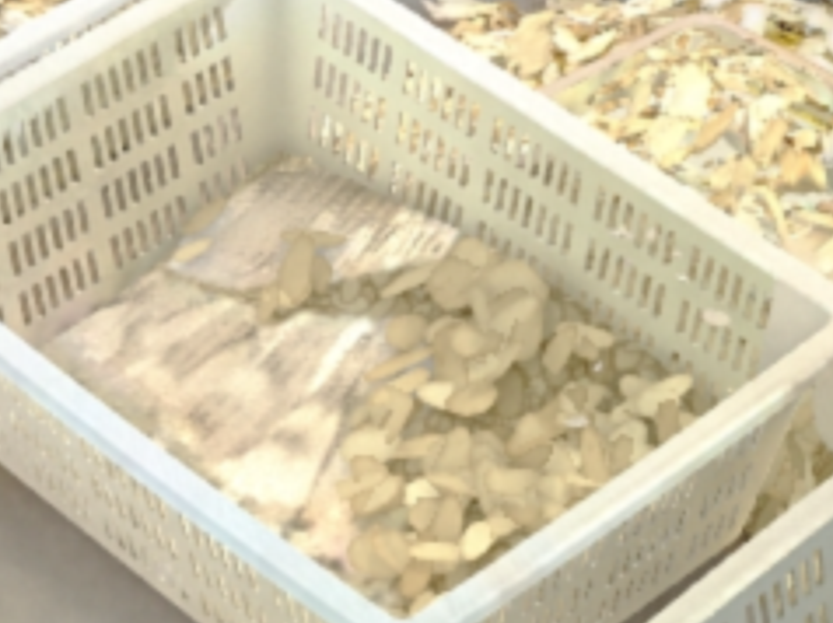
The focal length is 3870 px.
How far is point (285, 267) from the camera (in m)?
2.589
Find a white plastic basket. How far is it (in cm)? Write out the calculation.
Pixel: (824, 327)
Edge pixels: (32, 63), (676, 580)
Apparent size = sqrt((676 - 32)^2 + (580 - 63)^2) = 826 px
Actual size ≈ 53.6 cm
Depth = focal length * actual size / apparent size = 3870 * 53.6 / 826 = 251.1 cm
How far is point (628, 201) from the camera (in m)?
2.424
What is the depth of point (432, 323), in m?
2.513
